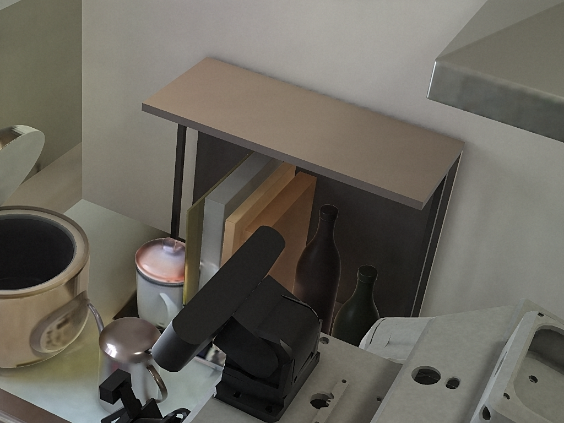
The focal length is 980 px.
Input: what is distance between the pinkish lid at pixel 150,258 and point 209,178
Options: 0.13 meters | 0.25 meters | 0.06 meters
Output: 0.25 meters
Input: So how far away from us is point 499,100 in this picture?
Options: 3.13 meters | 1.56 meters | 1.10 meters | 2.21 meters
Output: 1.10 meters
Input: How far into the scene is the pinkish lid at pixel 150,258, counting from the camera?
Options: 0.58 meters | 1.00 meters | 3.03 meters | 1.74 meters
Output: 1.74 meters
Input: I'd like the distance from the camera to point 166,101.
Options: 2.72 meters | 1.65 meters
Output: 1.65 meters
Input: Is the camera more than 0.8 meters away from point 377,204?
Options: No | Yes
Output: Yes
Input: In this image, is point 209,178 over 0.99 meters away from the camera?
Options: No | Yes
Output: Yes
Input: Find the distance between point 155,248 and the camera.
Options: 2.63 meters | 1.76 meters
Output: 1.76 meters
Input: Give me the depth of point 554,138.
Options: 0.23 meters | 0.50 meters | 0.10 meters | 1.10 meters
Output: 1.10 meters
